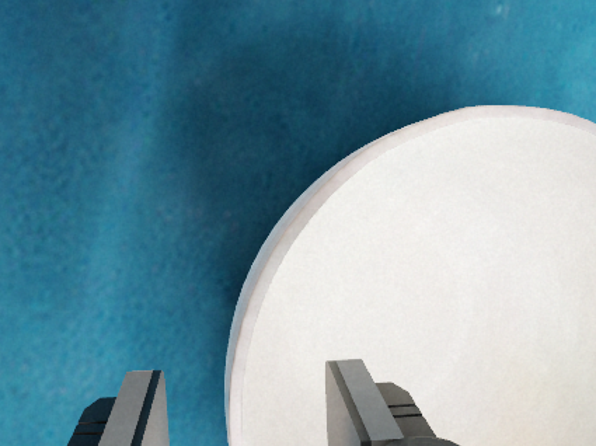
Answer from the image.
1. Tell me whether pixel <471, 157> is left or right of the end effector.
right
2. How much should the hand move in the plane normal to the approach direction to point right at pixel <38, 213> in centimetres? Just the number. Count right and down as positive.
(-4.9, -3.2)
3. Would the gripper still be short of pixel <471, 157> after advancing 2.3 cm in the direction it points? Reply YES or NO.
YES
4. how far up or down should you move the gripper, in its own frame, to line up on pixel <471, 157> in centimetres? Just the number. Positive means down.
-4.5
